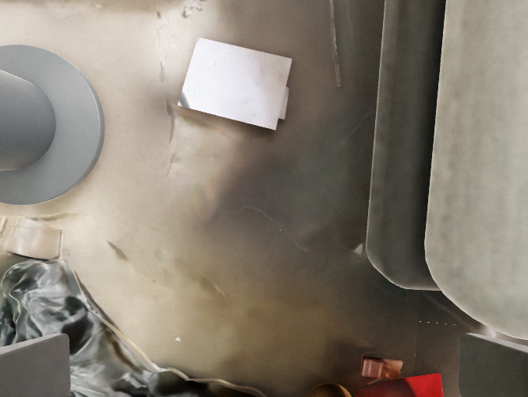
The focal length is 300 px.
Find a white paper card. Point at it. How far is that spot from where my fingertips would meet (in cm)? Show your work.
Where the fingertips would meet: pixel (264, 360), depth ≈ 6.9 cm
White paper card: pixel (233, 88), depth ≈ 30.2 cm
Forward = object depth − fingertip depth = 30.2 − 6.9 = 23.3 cm
Right of the fingertips ≈ -2.6 cm
Down from the fingertips ≈ -12.8 cm
Straight-line distance = √(forward² + right² + down²) = √(23.3² + (-2.6)² + (-12.8)²) = 26.7 cm
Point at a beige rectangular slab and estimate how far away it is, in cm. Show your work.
Pixel: (48, 241)
Edges: (7, 240), (60, 244)
Size in the image = √((60 − 7)² + (244 − 240)²) = 53 px
True size ≈ 5.4 cm
Depth = focal length × true size ÷ size in the image = 300 × 5.4 ÷ 53 = 30.6 cm
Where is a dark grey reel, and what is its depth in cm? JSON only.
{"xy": [9, 159], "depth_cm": 24.8}
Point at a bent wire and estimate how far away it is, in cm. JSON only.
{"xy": [333, 30], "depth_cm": 31.0}
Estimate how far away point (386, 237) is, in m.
0.23
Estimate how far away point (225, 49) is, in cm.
30.1
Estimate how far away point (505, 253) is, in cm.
14.2
